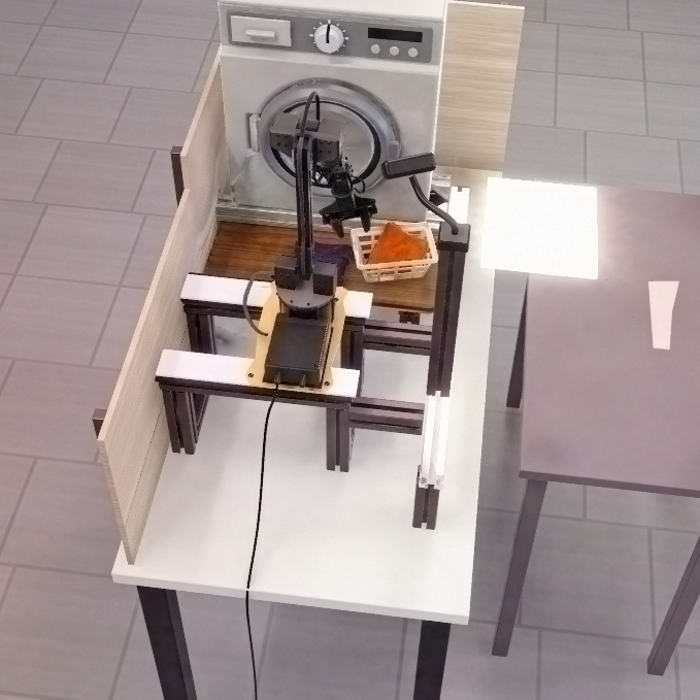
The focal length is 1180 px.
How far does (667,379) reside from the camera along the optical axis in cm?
221.2

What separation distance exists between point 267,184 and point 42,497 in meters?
1.130

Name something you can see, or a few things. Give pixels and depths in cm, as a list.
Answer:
- white plastic basket (359, 255): 218.6 cm
- washing machine soap drawer (252, 25): 197.3 cm

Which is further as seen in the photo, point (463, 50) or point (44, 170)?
point (44, 170)

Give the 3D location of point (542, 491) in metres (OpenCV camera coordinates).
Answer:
(0.351, 0.257, 2.150)

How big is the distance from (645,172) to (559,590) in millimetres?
1560

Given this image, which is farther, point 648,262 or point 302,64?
point 648,262

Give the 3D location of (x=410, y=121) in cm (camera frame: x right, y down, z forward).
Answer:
(10.7, -40.2, 206.5)

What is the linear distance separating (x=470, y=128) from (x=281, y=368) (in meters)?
0.902

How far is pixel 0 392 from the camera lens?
3.125 metres

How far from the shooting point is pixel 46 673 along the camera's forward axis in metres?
2.610

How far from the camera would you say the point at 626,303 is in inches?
92.17

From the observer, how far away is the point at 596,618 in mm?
2705

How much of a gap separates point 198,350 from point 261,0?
62.4 centimetres

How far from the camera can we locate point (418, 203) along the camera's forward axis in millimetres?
2207

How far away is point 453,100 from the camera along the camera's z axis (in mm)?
2475

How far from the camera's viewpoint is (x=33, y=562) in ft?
9.159

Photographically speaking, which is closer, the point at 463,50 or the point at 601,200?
the point at 463,50
